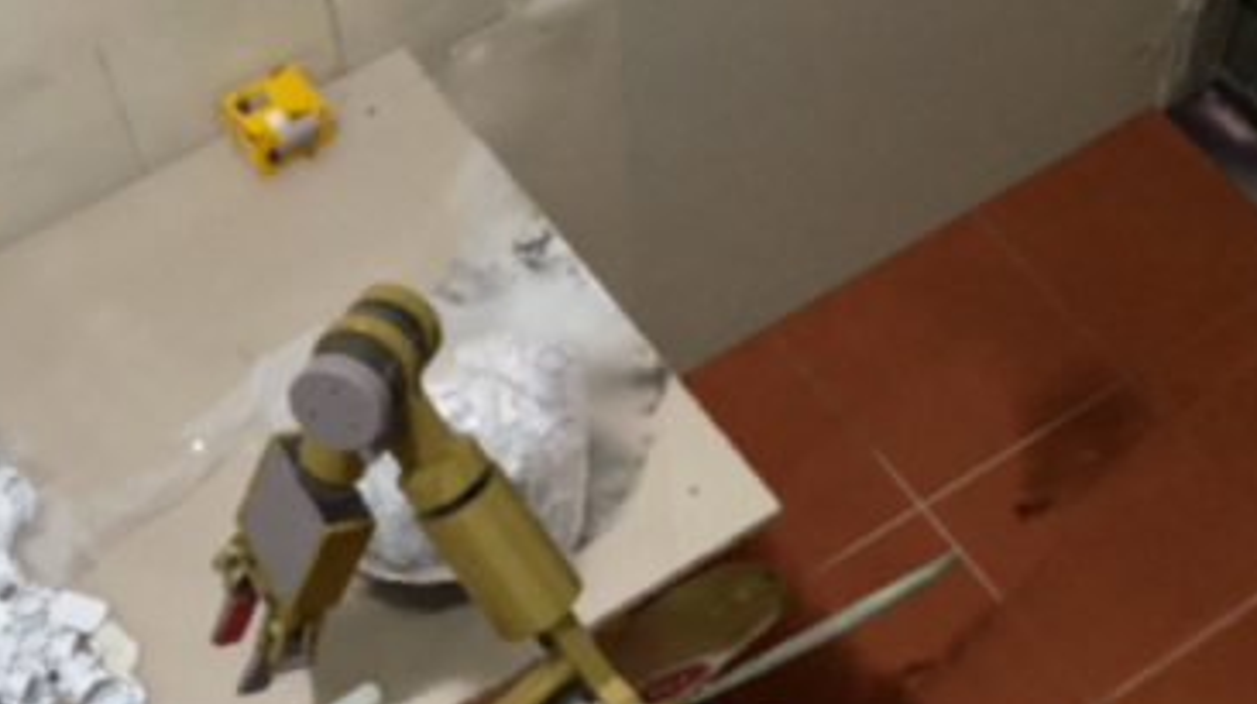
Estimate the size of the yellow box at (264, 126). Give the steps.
Real span ≈ 8.9 cm
Edges: (233, 142), (318, 99)
Span in pixels = sqrt((318 - 233)^2 + (142 - 99)^2) = 95 px
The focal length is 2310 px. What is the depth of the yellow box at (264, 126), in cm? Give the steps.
Distance = focal length * real span / span in pixels = 2310 * 8.9 / 95 = 216.4 cm
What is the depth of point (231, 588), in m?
1.681
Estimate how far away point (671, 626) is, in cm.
217.7
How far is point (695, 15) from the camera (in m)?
2.405
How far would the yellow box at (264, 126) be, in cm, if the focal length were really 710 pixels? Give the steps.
Distance = focal length * real span / span in pixels = 710 * 8.9 / 95 = 66.5 cm
